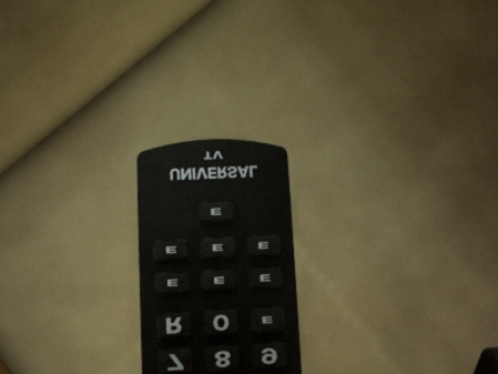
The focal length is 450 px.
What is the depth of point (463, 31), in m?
0.255
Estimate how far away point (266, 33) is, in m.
0.258
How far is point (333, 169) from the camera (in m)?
0.257
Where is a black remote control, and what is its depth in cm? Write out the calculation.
Pixel: (227, 341)
Edge pixels: (138, 267), (294, 263)
Span in the image = √((294 − 138)² + (267 − 263)²) = 156 px
Actual span ≈ 4.8 cm
Depth = focal length × actual span / span in the image = 450 × 4.8 / 156 = 13.8 cm
